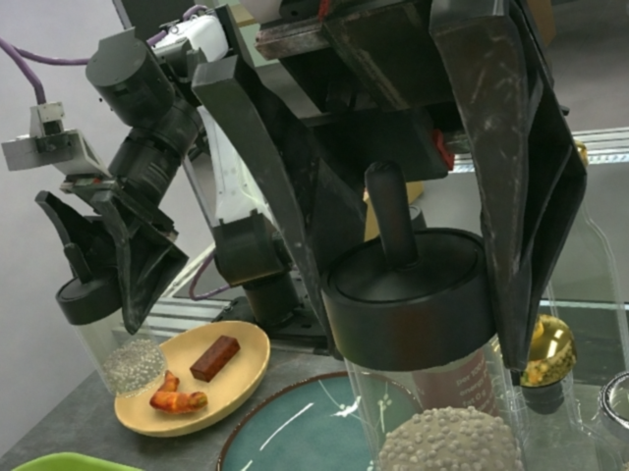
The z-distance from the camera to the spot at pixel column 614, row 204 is 924 mm.
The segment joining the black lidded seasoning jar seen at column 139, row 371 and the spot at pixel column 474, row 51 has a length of 497 mm.
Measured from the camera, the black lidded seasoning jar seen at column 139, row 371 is 616 mm away.
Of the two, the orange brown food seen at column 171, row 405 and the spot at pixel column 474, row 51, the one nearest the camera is the spot at pixel column 474, row 51.
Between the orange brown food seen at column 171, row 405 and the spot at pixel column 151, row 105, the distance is 370 mm.
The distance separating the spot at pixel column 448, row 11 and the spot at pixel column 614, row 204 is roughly 817 mm.
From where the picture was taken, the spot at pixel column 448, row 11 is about 190 mm away.
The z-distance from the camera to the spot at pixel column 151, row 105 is 608 mm.
